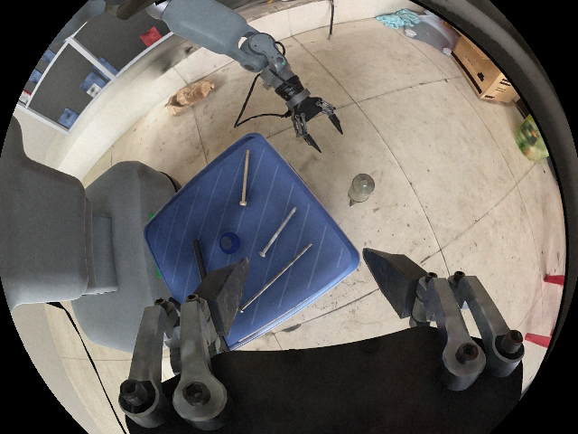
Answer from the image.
- camera depth of the silver cylindrical casing located at (362, 192): 464 millimetres
- farther one between the light blue cloth located at (388, 20) and the long metal fastener located at (310, 244): the light blue cloth
- the silver cylindrical casing located at (362, 192) distance from the light blue cloth located at (388, 20): 1157 millimetres
- range the brown paper bag located at (191, 92) to the long metal fastener located at (310, 244): 838 millimetres
- the spot at pixel (168, 23) to the spot at pixel (161, 235) straight line: 427 millimetres
- distance camera to the spot at pixel (258, 167): 242 millimetres
